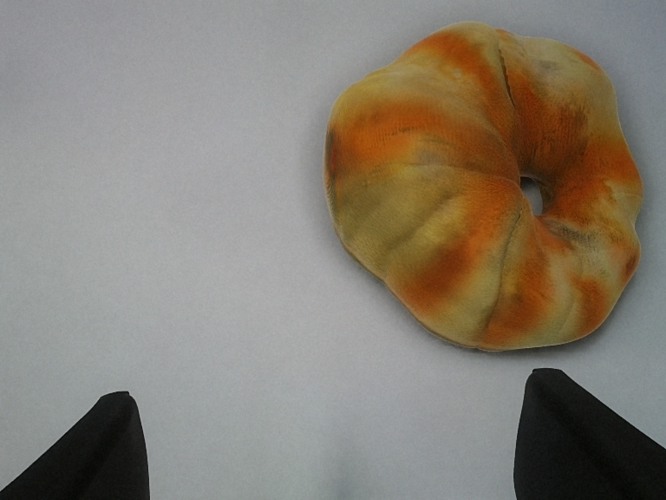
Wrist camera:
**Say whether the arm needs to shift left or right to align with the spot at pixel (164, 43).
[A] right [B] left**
B

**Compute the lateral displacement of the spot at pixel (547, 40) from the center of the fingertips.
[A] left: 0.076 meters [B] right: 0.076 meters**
B

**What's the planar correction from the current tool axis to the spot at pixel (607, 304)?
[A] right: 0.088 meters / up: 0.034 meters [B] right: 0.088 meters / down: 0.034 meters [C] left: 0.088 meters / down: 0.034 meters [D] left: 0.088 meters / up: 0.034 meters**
B

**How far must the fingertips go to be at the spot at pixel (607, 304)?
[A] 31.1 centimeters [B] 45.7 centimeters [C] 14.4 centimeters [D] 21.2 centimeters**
C

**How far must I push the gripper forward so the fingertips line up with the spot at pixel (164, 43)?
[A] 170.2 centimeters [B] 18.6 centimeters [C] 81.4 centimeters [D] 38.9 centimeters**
B

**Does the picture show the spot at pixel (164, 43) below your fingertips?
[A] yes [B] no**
B

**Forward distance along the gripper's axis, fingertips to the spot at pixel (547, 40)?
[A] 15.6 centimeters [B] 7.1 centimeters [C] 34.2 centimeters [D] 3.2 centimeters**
A

